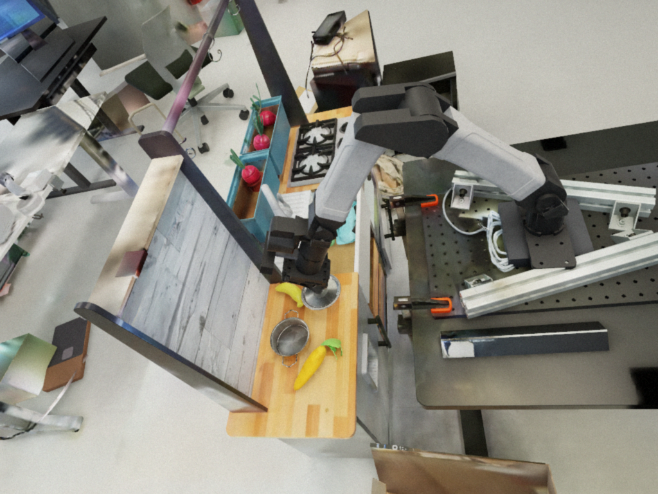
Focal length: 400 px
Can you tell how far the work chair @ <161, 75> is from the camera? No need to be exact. 2.31 m
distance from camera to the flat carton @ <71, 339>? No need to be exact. 1.94 m
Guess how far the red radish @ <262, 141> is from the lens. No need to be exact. 1.20 m
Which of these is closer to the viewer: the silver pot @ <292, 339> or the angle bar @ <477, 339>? The angle bar
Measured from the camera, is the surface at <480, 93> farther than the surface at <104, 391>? Yes
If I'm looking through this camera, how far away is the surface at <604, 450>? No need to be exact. 1.15 m
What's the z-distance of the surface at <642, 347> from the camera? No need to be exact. 0.64 m
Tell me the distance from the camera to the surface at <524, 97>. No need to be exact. 2.07 m
